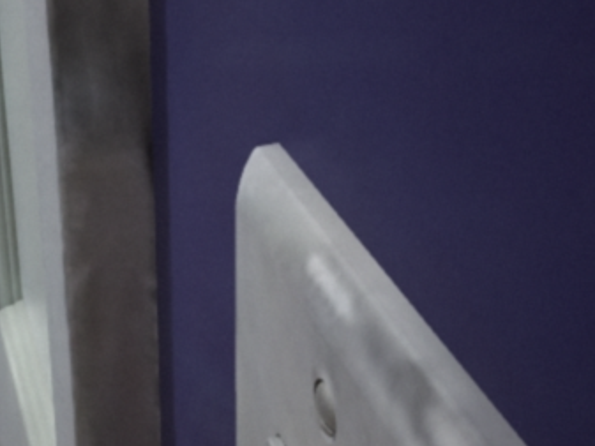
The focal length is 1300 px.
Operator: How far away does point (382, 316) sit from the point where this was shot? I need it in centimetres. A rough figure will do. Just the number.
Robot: 13
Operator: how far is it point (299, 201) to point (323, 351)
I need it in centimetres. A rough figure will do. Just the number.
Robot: 2
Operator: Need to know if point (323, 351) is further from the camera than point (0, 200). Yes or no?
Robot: No
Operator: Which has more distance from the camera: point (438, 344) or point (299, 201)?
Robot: point (299, 201)
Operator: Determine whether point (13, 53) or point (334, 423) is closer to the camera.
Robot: point (334, 423)
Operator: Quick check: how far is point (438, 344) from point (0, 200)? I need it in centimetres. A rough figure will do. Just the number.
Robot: 63
